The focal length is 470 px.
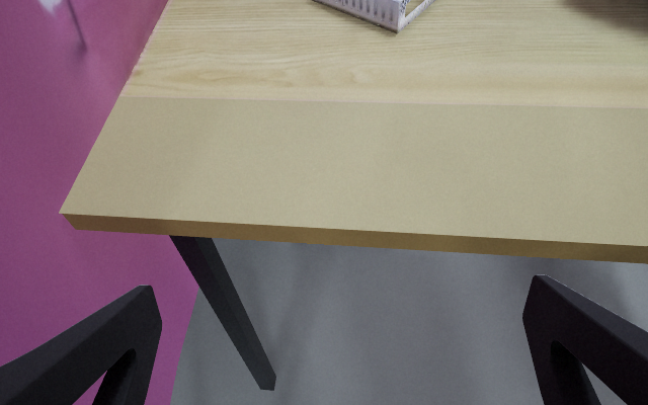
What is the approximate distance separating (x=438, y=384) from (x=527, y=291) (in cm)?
31.9

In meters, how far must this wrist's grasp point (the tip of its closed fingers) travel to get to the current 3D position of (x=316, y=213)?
0.271

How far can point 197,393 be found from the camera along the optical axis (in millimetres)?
1027

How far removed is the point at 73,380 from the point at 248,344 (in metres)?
0.757

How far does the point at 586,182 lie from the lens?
38.5cm

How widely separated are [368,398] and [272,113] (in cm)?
75.0

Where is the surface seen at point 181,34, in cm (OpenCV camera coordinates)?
(-16.8, -19.8, 55.4)

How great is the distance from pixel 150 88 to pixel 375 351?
2.566 feet

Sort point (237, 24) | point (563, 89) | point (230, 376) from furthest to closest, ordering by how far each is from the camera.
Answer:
point (230, 376) → point (237, 24) → point (563, 89)

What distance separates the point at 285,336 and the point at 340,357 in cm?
13.9

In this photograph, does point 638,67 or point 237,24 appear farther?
point 237,24

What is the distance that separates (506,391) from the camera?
0.988 meters

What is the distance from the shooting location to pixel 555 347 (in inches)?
3.89

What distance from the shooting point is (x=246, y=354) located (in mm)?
846

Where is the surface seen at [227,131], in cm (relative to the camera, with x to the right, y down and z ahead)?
(-9.3, -6.8, 45.0)

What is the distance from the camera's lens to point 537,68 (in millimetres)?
476

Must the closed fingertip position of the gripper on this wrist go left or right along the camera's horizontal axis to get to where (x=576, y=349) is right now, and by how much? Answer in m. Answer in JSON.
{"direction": "right", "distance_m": 0.044}

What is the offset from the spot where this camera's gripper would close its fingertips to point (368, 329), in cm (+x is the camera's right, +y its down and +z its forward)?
(9.9, 27.1, 97.6)

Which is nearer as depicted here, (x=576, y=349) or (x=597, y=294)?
(x=576, y=349)

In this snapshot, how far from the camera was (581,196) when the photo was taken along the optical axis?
0.377 m

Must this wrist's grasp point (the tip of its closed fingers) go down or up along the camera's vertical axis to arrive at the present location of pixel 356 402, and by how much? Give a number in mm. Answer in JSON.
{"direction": "down", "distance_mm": 400}

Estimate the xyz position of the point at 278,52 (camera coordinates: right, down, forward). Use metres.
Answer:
(-0.050, -0.167, 0.521)

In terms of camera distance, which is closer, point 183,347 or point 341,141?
point 341,141

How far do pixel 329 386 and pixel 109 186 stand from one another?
2.483ft

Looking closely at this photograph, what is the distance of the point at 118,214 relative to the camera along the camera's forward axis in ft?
1.301

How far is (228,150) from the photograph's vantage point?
1.424 feet

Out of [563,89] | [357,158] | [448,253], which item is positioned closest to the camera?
[357,158]
